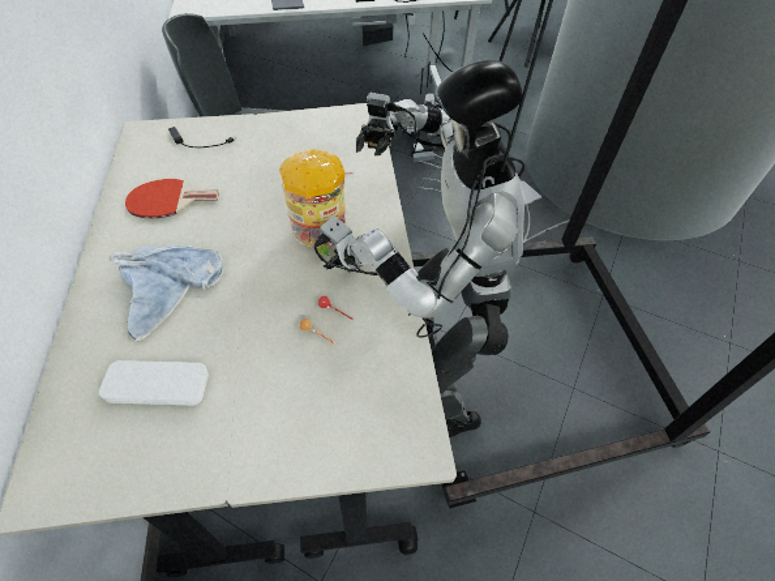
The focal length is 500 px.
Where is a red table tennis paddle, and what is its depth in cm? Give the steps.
Pixel: (176, 197)
Edges: (125, 198), (217, 198)
Span in pixels = 217 - 125 = 92 px
Actual span ≈ 25.3 cm
Depth = focal length · actual span / span in pixels = 500 · 25.3 / 92 = 137.5 cm
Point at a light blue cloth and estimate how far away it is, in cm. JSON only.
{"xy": [165, 289], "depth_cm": 114.3}
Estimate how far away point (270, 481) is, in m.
0.89
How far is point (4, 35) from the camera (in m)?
1.04
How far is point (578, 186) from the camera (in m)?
2.34
